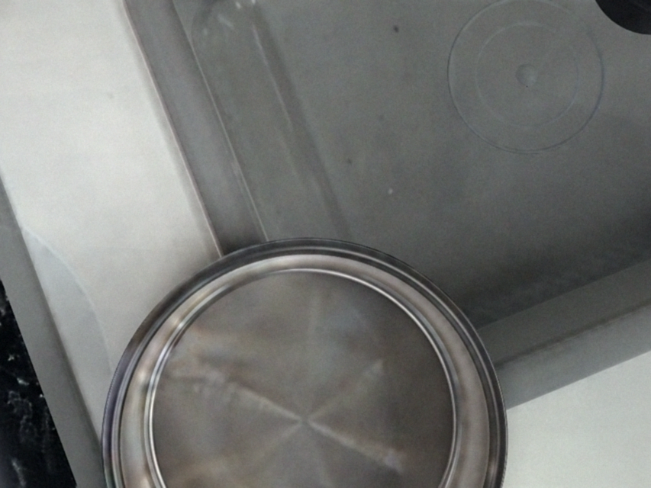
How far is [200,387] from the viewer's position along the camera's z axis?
23.9 centimetres

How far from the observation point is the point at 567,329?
0.254 meters

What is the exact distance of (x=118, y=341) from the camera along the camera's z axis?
246 mm

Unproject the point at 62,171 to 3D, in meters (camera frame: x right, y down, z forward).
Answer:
(-0.074, -0.021, 0.247)

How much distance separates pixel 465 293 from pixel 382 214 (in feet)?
0.136

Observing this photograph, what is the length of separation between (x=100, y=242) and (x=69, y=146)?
2.8 centimetres

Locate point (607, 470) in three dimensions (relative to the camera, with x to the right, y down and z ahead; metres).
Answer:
(0.080, 0.065, 0.250)

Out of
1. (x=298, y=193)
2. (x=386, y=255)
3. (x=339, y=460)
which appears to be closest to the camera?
(x=386, y=255)

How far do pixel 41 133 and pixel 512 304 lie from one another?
171mm

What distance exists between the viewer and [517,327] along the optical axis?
0.933ft

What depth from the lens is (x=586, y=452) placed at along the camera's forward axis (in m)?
0.250

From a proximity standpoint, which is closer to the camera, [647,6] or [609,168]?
[647,6]

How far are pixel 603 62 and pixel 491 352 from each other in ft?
0.417

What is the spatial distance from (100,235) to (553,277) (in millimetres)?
163

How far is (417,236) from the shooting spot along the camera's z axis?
12.46 inches

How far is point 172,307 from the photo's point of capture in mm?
213

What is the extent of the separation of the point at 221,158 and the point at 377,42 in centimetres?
10.2

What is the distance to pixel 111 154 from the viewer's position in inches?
9.78

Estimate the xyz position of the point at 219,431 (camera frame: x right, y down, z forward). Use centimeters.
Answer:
(-2.9, 5.1, 23.9)

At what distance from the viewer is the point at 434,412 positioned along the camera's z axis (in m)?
0.242

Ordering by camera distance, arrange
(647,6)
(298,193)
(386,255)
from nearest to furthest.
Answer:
(647,6) < (386,255) < (298,193)

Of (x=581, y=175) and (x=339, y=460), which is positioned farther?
(x=581, y=175)

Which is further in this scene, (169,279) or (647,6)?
(169,279)
